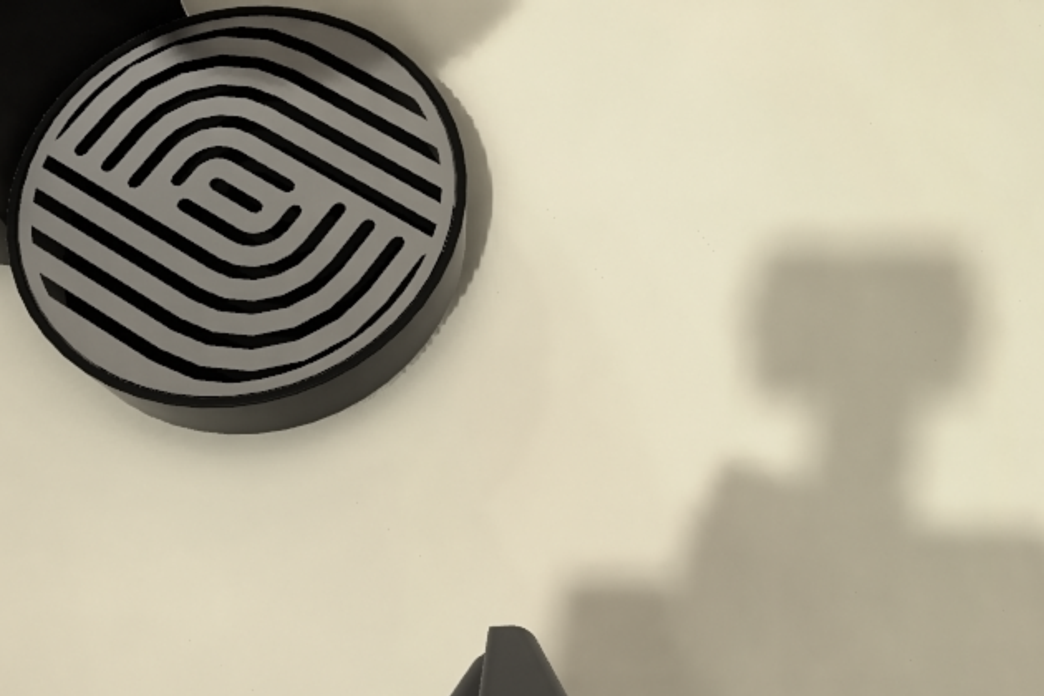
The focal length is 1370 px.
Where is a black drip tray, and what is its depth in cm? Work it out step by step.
Pixel: (292, 297)
Edges: (6, 219), (465, 219)
Apparent size = 465 − 6 = 459 px
Actual size ≈ 10.9 cm
Depth = focal length × actual size ÷ apparent size = 1370 × 10.9 ÷ 459 = 32.5 cm
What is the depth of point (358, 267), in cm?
31.3
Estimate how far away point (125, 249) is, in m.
0.344
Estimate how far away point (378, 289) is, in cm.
31.1
